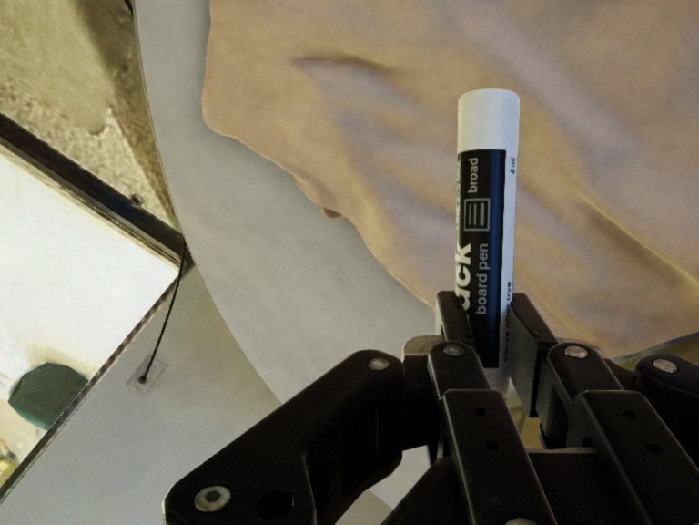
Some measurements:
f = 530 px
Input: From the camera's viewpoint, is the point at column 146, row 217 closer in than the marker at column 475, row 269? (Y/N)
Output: N.
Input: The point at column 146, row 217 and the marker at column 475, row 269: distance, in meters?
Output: 1.939 m.
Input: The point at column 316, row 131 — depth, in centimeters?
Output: 25.4 cm.
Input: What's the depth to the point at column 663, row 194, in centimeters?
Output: 20.6 cm.
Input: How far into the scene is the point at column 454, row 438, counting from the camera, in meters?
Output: 0.090 m.
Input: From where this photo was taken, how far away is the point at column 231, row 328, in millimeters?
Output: 518 mm.
